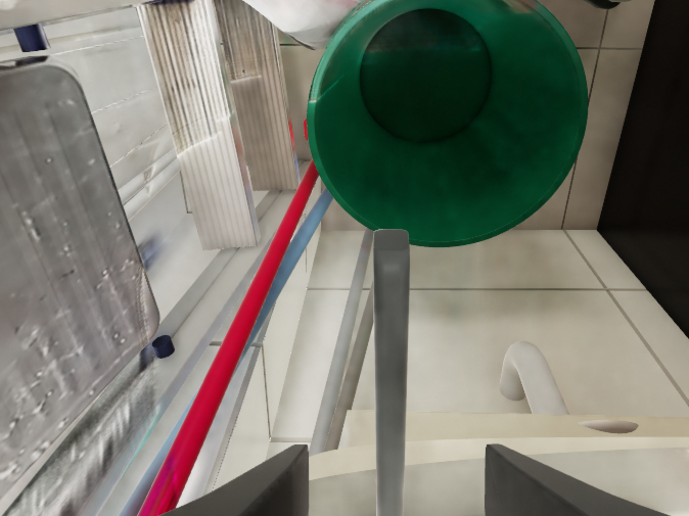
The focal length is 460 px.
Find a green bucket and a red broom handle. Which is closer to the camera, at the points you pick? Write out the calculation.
Green bucket: pixel (433, 79), depth: about 95.8 cm
Red broom handle: pixel (232, 352), depth: about 43.5 cm
Depths: 43.5 < 95.8
Closer: red broom handle
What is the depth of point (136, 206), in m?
0.592
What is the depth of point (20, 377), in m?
0.309
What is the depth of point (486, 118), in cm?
94.9
